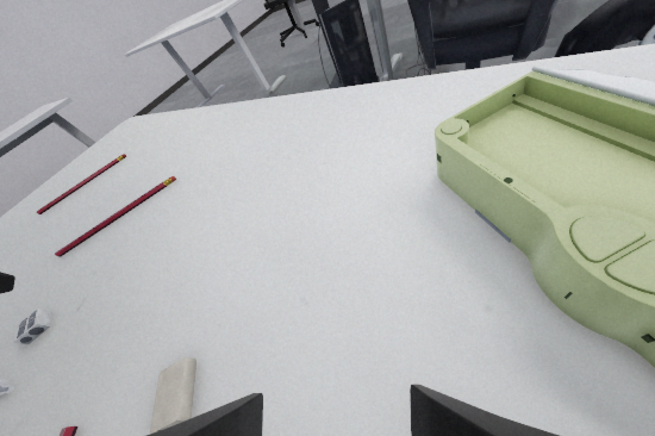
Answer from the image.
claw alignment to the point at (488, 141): 11 centimetres right, 12 centimetres up
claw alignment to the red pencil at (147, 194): 30 centimetres left, 11 centimetres up
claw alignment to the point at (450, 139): 7 centimetres right, 12 centimetres up
